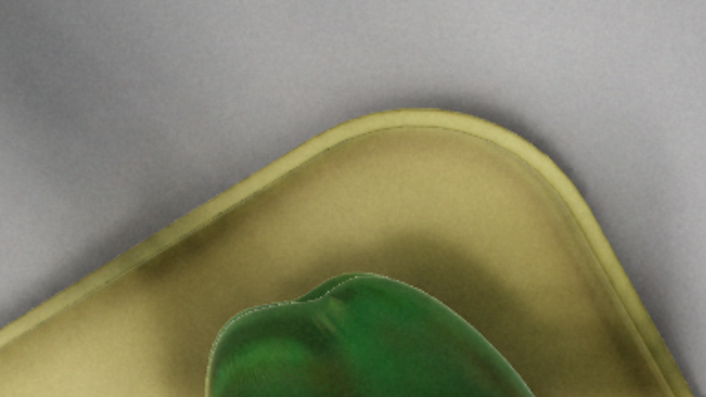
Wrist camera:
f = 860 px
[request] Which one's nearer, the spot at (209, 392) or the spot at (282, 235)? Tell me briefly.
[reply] That's the spot at (209, 392).
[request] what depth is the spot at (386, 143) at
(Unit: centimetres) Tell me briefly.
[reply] The depth is 20.1cm.
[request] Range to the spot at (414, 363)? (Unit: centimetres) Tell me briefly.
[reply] About 14.7cm.
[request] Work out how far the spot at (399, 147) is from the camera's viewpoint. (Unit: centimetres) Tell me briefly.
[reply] About 20.1cm.
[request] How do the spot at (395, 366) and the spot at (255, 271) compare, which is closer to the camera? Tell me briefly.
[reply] The spot at (395, 366).
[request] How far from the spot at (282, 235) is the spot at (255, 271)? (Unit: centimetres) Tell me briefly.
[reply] approx 1.2cm
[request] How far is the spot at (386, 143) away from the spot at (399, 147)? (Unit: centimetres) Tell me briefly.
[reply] ~0.3cm
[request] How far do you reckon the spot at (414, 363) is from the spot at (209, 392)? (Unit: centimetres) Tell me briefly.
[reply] Around 3.8cm, point to point.
